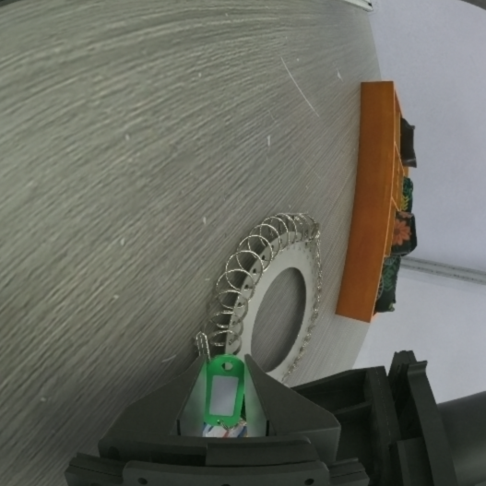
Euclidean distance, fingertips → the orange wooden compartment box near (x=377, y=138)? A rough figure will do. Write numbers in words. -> thirty-five centimetres
